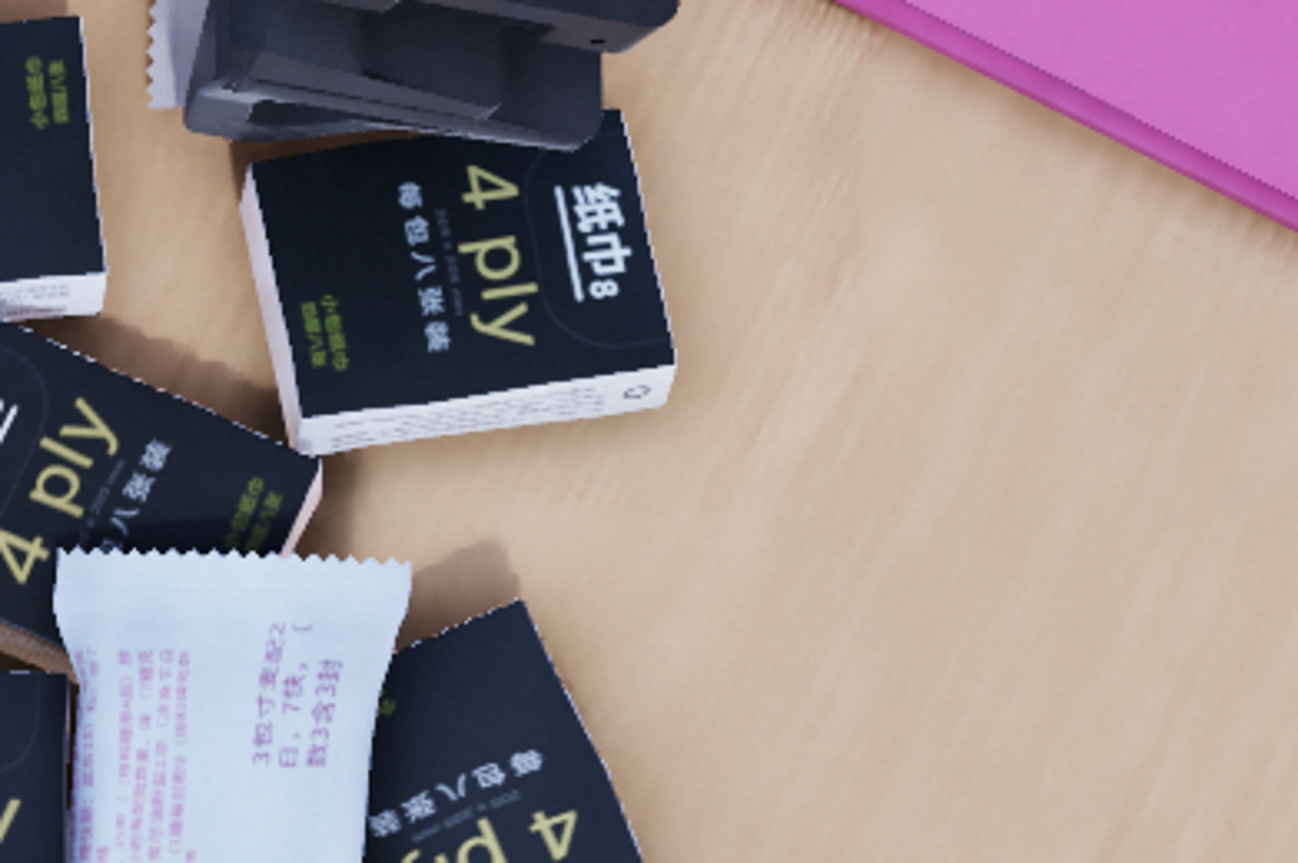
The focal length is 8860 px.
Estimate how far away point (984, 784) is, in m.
1.45
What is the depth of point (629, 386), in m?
1.46
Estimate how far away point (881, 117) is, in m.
1.49
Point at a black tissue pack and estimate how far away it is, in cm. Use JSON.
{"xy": [419, 323], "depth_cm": 145.4}
